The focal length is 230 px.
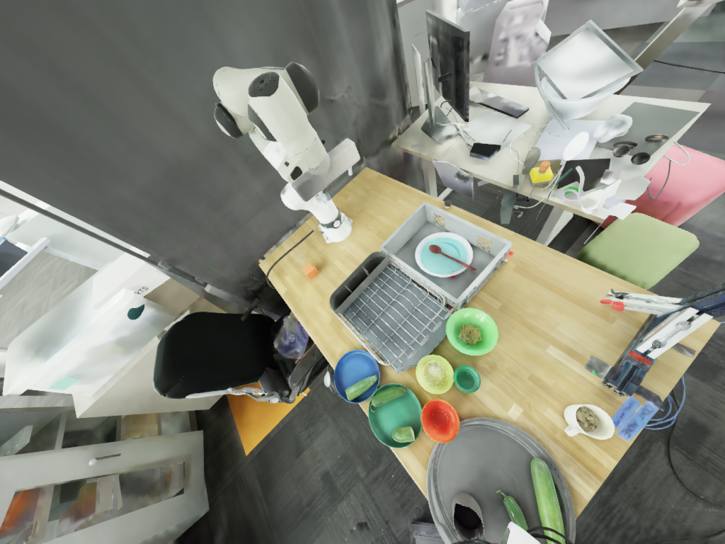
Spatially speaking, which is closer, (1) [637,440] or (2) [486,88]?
(1) [637,440]

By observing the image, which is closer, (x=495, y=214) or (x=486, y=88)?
(x=486, y=88)

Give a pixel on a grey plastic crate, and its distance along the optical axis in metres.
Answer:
(415, 229), 1.049 metres

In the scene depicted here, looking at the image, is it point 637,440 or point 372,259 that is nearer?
point 372,259

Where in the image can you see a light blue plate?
(435, 264)

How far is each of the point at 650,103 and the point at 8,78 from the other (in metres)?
2.229

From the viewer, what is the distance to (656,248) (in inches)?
41.49

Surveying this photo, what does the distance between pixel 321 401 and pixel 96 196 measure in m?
1.586

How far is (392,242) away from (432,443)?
727 mm

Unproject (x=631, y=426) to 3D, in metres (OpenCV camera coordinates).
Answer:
(0.697, 0.399, 0.584)

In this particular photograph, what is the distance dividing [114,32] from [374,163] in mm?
1200

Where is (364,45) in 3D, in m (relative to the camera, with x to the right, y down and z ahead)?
(0.009, -1.130, 1.127)

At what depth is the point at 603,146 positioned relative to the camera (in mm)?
955

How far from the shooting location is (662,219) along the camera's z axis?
3.984 ft

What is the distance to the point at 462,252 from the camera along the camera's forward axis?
942 millimetres

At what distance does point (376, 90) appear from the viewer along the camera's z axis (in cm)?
129.5

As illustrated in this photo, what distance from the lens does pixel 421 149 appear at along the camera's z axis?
133.2 cm

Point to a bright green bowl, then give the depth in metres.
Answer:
[486,329], 0.780 metres

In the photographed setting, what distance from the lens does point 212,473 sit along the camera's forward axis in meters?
1.643

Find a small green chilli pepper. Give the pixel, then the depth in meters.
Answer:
(514,513), 0.564 meters

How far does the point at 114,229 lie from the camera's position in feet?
2.930

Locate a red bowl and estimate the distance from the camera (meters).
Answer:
(441, 418), 0.723 meters
